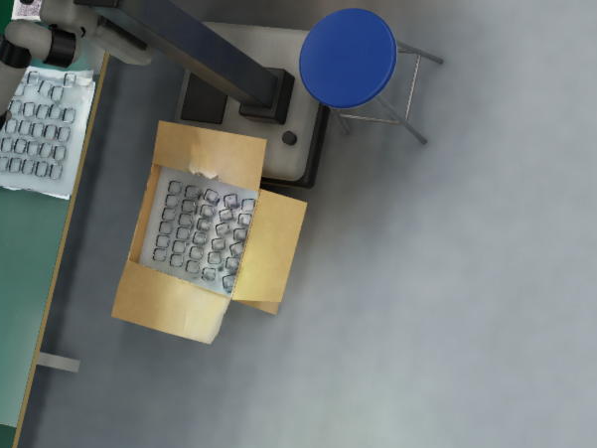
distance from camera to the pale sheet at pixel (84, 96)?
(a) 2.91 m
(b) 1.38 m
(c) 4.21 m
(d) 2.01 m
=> c
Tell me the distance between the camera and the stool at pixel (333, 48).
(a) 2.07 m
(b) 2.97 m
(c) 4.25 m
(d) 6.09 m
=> c
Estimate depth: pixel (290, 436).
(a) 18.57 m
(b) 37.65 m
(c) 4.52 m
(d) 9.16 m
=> c
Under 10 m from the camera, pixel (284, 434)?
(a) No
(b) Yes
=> b
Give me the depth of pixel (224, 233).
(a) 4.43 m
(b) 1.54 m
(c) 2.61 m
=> a
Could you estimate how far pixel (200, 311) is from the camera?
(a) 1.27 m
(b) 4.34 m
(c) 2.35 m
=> b
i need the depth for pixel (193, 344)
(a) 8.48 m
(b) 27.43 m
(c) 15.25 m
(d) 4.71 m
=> d
